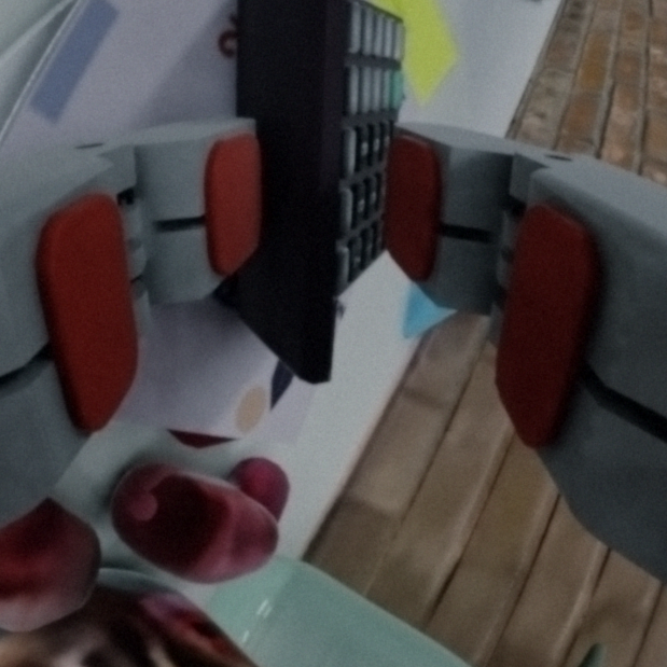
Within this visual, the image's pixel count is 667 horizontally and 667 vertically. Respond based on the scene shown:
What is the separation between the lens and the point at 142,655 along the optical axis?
0.545 ft

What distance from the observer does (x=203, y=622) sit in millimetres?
209

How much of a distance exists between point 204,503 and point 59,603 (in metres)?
0.068

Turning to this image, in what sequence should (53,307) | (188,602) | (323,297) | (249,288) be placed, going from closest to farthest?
1. (53,307)
2. (323,297)
3. (249,288)
4. (188,602)

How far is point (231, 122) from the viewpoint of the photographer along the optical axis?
0.408 ft

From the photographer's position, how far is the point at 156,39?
0.121 meters

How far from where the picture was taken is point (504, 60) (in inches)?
22.98

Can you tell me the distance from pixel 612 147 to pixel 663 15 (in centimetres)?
51.9

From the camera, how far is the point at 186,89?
0.137m

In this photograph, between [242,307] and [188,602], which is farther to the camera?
[188,602]

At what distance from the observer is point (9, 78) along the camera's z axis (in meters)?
0.114

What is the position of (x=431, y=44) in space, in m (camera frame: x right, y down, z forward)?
(0.054, -0.155, 0.257)

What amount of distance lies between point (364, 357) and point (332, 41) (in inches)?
12.95

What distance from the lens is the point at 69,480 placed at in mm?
188

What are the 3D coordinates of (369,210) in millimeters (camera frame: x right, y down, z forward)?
(15, -50, 217)

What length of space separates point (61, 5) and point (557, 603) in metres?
0.484

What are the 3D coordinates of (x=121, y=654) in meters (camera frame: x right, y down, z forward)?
(-0.076, 0.119, 0.162)

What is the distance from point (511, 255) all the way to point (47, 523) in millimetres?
156

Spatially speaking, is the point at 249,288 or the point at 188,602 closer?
the point at 249,288

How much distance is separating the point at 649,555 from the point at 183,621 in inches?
7.86

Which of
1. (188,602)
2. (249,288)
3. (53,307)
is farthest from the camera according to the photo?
(188,602)

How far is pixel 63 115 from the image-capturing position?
0.347 ft
